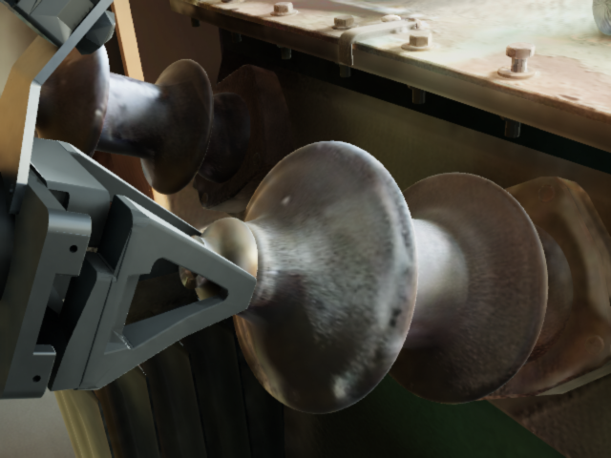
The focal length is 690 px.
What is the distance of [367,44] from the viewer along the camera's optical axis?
1.728 feet

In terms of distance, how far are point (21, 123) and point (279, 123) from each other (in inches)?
18.40

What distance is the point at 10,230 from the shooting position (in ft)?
0.735

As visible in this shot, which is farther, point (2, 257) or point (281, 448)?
point (281, 448)

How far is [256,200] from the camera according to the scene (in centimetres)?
36.0

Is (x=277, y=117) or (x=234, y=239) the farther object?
(x=277, y=117)

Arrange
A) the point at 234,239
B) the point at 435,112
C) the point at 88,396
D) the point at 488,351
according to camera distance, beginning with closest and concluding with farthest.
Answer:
the point at 234,239 < the point at 488,351 < the point at 435,112 < the point at 88,396

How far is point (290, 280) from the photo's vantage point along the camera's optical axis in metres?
0.302

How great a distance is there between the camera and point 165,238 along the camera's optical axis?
23.9 centimetres

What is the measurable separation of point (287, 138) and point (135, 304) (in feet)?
0.815

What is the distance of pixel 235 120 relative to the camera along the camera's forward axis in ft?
2.219

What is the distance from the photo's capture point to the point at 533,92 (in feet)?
1.351

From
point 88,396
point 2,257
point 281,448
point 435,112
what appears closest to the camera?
point 2,257

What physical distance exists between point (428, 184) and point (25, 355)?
10.42 inches

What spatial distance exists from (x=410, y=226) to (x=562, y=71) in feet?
0.697

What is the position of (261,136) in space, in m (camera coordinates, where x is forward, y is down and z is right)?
(0.666, -0.089, -0.043)

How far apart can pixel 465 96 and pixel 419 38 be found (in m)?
0.067

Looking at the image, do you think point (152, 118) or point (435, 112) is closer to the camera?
point (435, 112)

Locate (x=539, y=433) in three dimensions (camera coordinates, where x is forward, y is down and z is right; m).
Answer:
(0.456, 0.135, 0.154)

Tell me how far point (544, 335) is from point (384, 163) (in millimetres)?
225

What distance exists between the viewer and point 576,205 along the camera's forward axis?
416 millimetres

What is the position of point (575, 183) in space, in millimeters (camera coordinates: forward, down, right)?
(440, -29, 171)

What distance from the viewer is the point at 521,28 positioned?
0.536 m
